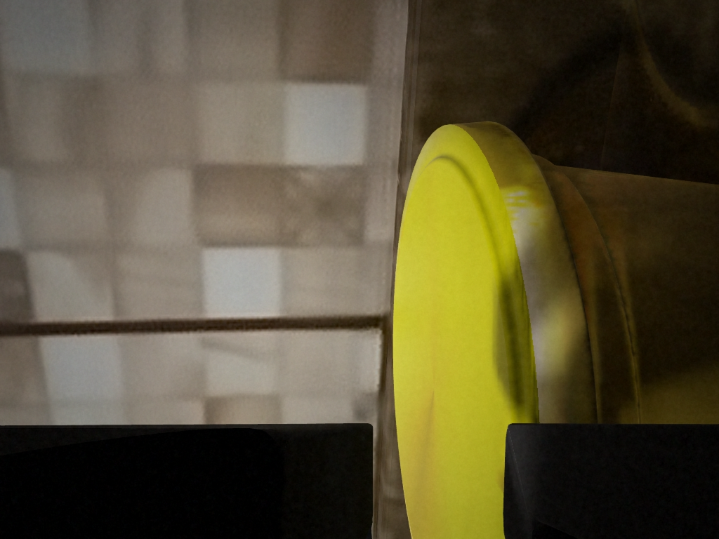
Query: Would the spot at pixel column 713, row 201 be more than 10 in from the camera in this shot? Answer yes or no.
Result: no
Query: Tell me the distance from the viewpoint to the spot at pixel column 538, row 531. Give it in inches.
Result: 3.0 in
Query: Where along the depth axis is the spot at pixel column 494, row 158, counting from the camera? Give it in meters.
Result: 0.126 m
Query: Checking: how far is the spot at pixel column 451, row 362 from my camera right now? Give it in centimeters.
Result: 14.6 cm
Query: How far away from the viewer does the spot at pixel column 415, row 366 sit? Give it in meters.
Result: 0.180 m
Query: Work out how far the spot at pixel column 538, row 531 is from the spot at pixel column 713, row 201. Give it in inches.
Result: 3.7 in
